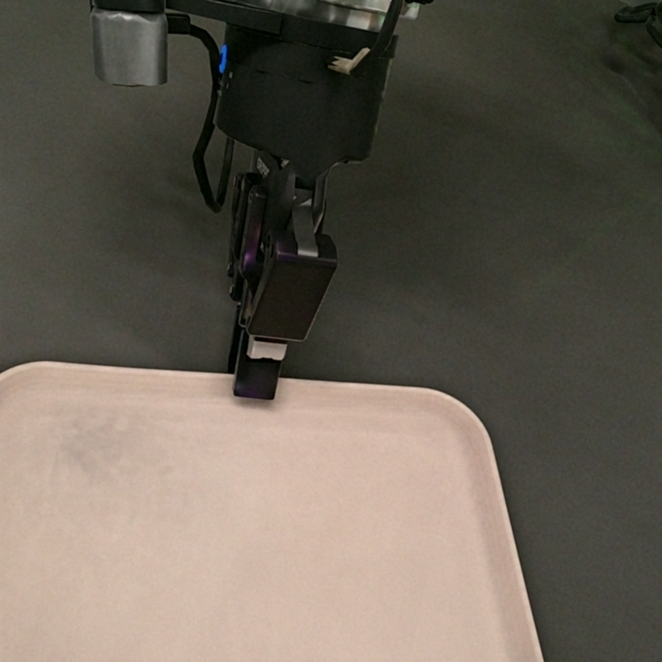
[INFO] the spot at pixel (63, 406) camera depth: 41.1 centimeters
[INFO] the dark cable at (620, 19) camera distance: 75.6 centimeters
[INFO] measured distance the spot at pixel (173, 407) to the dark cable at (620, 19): 57.1 centimeters
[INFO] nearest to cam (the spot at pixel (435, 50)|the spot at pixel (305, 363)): the spot at pixel (305, 363)
